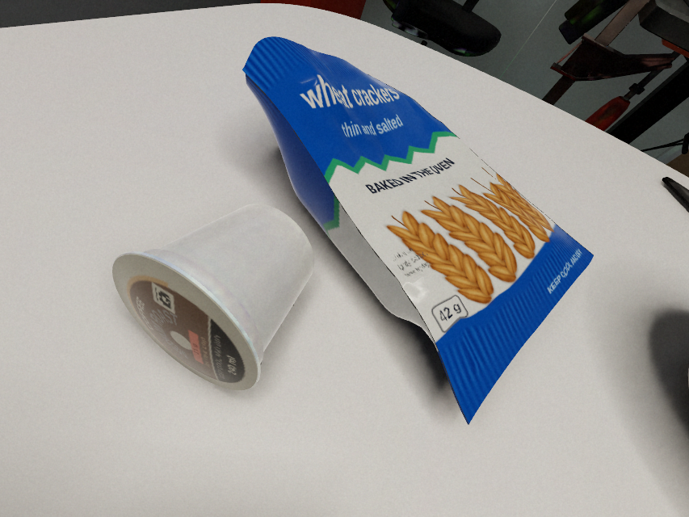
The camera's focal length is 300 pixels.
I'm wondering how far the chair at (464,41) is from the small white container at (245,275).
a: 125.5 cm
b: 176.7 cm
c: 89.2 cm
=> b
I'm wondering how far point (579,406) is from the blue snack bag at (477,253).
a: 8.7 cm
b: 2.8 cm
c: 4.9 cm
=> a
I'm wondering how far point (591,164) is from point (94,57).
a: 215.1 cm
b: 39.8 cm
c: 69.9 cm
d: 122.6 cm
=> b
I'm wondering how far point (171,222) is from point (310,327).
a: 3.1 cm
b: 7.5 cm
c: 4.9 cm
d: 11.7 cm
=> b
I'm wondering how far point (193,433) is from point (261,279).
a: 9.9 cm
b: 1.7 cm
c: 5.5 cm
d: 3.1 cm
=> c
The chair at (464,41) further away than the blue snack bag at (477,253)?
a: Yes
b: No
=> a
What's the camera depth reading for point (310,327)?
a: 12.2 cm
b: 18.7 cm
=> a
